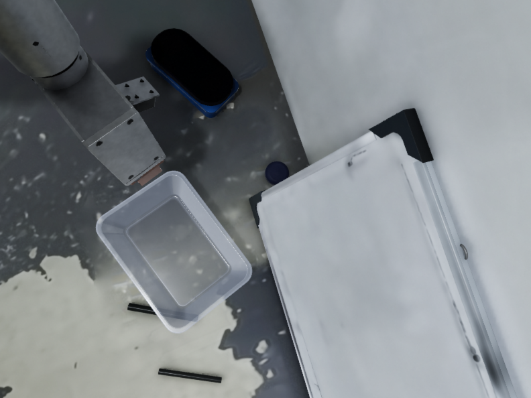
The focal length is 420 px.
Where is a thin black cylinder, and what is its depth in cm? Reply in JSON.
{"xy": [201, 376], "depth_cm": 51.7}
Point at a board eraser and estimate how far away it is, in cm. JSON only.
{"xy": [171, 55], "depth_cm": 54.2}
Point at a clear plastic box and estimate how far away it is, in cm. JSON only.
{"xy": [200, 255], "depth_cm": 54.9}
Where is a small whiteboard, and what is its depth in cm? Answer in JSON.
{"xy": [371, 334], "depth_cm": 40.1}
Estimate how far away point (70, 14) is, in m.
0.578
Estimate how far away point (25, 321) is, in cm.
49.7
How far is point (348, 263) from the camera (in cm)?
41.0
